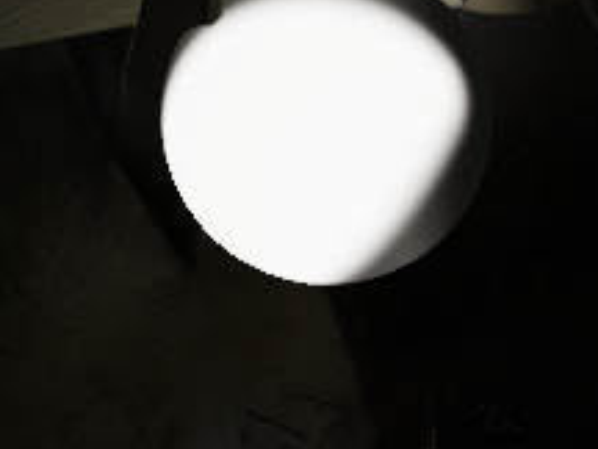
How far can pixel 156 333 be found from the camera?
27.7 centimetres

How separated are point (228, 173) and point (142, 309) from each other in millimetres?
145

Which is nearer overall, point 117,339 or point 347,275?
point 347,275

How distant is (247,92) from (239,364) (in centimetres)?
16.8

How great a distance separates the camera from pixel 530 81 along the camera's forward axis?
42.8 centimetres

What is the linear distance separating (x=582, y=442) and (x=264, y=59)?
33.9 centimetres

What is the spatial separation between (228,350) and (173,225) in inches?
2.27

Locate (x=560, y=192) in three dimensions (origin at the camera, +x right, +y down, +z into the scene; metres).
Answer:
(0.173, -0.021, 0.415)

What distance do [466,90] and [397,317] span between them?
22.3 cm

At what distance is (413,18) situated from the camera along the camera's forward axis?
144 mm

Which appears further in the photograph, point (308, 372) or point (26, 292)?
point (308, 372)

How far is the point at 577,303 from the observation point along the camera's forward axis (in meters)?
0.40

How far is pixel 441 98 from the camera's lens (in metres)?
0.14

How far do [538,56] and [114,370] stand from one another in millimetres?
336

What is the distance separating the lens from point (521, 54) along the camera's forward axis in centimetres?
43.1

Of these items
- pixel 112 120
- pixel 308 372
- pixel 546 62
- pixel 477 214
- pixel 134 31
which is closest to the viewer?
pixel 134 31

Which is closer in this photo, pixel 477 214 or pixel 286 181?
pixel 286 181

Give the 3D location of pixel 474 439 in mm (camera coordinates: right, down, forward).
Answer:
(98, 118, 357)

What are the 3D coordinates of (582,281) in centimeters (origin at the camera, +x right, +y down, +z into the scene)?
(18.3, 3.7, 40.5)

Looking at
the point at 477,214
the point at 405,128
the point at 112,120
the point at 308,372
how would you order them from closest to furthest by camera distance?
the point at 405,128, the point at 112,120, the point at 308,372, the point at 477,214

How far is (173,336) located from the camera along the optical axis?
279 millimetres

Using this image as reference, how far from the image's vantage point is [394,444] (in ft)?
1.12

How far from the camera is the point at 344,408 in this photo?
29.3 cm
